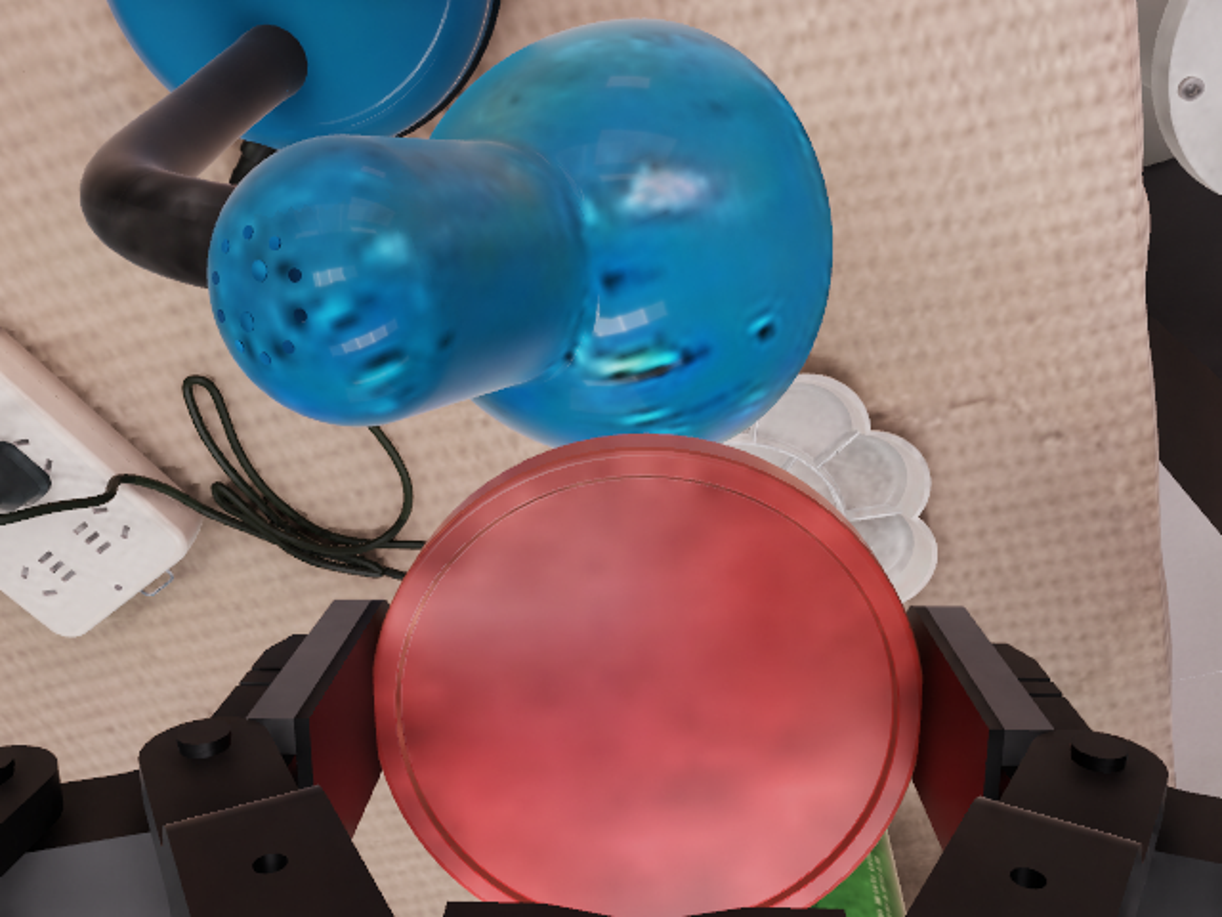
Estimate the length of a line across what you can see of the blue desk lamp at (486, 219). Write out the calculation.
Physical span: about 16.4 cm
Opposite edges: (82, 177), (832, 256)
Span in pixels = sqrt((832 - 82)^2 + (256 - 177)^2) = 754 px
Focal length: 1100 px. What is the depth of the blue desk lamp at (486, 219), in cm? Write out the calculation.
Distance = focal length * physical span / span in pixels = 1100 * 16.4 / 754 = 23.9 cm
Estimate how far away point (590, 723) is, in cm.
14.2
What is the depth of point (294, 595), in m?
0.537
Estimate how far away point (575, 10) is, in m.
0.406
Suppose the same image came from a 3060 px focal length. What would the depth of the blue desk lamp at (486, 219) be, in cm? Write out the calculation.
Distance = focal length * physical span / span in pixels = 3060 * 16.4 / 754 = 66.6 cm
